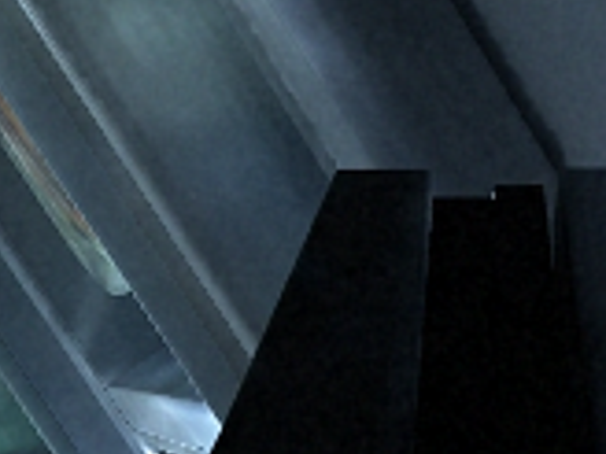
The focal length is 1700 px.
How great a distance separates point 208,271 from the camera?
0.489 m

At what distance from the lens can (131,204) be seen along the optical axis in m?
0.493

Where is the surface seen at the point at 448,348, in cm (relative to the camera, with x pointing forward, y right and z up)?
(5.6, 0.5, -0.4)

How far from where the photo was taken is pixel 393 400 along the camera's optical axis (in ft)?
0.166

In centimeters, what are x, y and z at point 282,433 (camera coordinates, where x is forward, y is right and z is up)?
(4.9, -0.1, -0.6)

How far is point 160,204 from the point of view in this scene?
487mm

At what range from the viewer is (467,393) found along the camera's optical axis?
53 millimetres

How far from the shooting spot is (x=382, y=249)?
6.2cm

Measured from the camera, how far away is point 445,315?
5.8 centimetres

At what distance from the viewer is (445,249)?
0.209 ft

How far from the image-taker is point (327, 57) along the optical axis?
0.490 m
